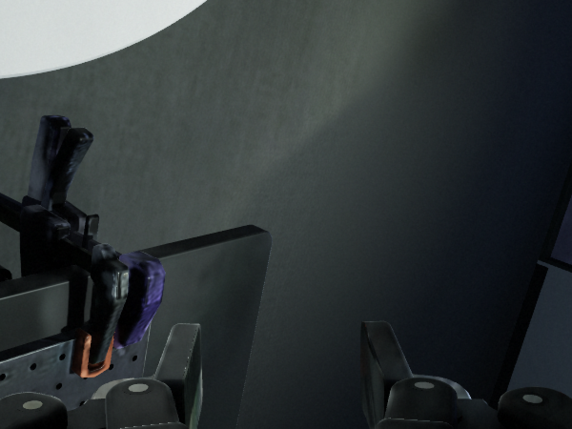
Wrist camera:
distance from camera to point x=370, y=356	17 cm
est. distance point x=190, y=374 to point x=370, y=356	4 cm
point x=47, y=389 range from camera	57 cm
point x=190, y=374 camera depth	16 cm
farther item, point x=53, y=214 vs point x=545, y=403	Point x=53, y=214
